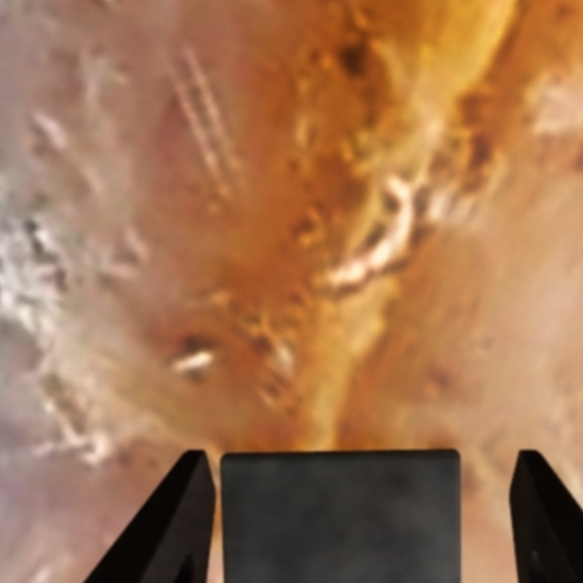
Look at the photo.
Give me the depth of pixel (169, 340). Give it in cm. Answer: 14.5cm.
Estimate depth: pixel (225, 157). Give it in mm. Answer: 139mm.
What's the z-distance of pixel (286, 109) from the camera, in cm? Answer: 13.6cm.
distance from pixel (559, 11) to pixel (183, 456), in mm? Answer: 117mm.
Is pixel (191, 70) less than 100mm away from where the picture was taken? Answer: No.
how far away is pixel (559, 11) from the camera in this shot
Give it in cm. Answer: 12.7cm.
